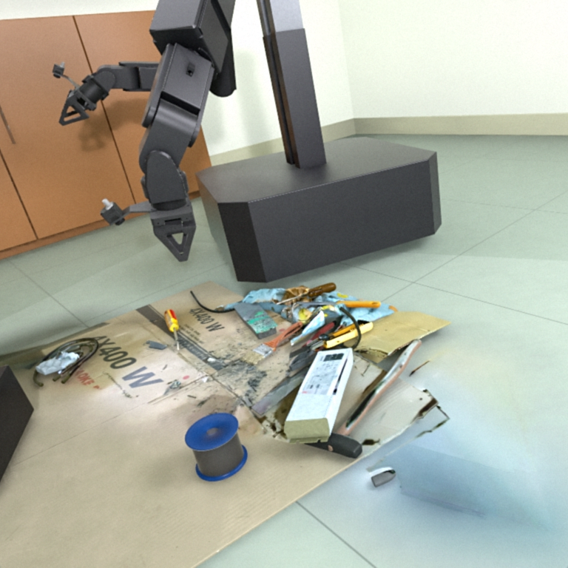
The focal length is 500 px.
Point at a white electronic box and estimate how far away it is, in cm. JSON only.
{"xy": [305, 420], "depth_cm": 71.3}
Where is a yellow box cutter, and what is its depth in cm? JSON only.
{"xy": [345, 336], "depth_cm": 97.0}
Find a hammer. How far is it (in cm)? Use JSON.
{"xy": [336, 444], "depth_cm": 71.1}
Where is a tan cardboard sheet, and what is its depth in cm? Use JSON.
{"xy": [383, 333], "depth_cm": 98.2}
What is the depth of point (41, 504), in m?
0.714
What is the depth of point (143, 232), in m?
1.989
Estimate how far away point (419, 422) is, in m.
0.771
